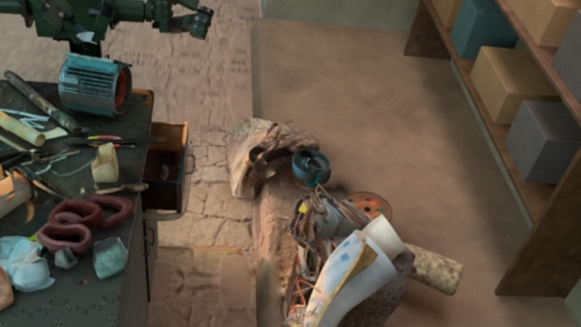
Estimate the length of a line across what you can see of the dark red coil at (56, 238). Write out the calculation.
Real size ≈ 14.5 cm
Edges: (36, 238), (91, 238)
Apparent size = 91 − 36 = 55 px
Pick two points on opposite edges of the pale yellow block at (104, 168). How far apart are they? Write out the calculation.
Real size ≈ 12.7 cm
Edges: (104, 143), (104, 182)
Apparent size = 182 − 143 = 39 px
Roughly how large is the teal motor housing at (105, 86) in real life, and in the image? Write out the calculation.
Real size ≈ 26.7 cm
Edges: (59, 79), (131, 91)
Apparent size = √((131 − 59)² + (91 − 79)²) = 73 px
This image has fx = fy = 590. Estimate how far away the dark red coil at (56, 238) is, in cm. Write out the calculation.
Depth = focal length × real size ÷ apparent size = 590 × 14.5 ÷ 55 = 155.5 cm
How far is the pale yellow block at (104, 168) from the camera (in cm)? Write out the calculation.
Depth = focal length × real size ÷ apparent size = 590 × 12.7 ÷ 39 = 192.1 cm
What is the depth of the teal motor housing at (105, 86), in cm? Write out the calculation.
Depth = focal length × real size ÷ apparent size = 590 × 26.7 ÷ 73 = 215.8 cm
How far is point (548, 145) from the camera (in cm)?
259.9
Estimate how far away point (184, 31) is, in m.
2.351
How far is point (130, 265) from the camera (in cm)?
186.5
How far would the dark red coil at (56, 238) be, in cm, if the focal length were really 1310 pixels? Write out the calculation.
Depth = focal length × real size ÷ apparent size = 1310 × 14.5 ÷ 55 = 345.4 cm
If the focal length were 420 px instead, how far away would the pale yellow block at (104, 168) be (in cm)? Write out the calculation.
Depth = focal length × real size ÷ apparent size = 420 × 12.7 ÷ 39 = 136.8 cm
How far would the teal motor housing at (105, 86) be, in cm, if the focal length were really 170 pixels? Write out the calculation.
Depth = focal length × real size ÷ apparent size = 170 × 26.7 ÷ 73 = 62.2 cm
